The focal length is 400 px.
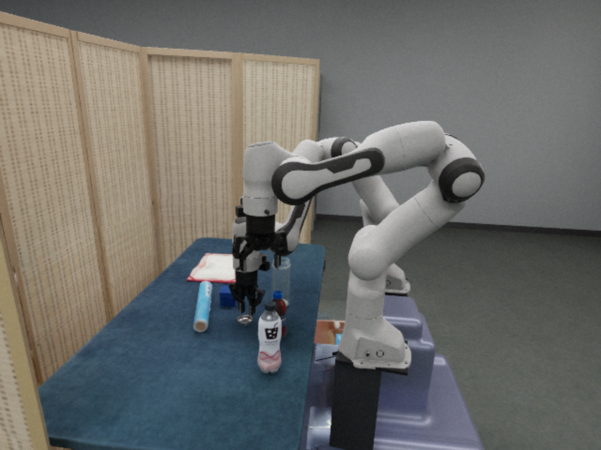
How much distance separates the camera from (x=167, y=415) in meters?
0.975

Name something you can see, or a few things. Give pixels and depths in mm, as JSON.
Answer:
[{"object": "bright blue long roll", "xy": [206, 298], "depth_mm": 1456}]

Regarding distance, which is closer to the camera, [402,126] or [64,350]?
[402,126]

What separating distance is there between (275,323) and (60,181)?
1.080 metres

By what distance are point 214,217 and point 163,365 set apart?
134.4 cm

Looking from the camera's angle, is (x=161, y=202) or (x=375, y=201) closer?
(x=375, y=201)

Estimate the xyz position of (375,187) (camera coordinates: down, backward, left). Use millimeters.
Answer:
(-142, -1529, -285)

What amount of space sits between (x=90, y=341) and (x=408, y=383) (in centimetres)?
107.6

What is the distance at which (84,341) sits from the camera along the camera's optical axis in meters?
1.760

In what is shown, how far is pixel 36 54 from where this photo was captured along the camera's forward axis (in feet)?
4.615

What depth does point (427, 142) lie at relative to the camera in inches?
36.25

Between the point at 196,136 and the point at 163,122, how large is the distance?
0.186m

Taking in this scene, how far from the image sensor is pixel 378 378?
1.195 meters

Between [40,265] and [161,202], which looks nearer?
[40,265]

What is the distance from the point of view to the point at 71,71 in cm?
158.9

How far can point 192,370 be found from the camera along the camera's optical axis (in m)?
1.138

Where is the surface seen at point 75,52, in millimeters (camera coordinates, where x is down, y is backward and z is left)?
(-688, -1598, 898)

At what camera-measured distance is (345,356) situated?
121.4cm
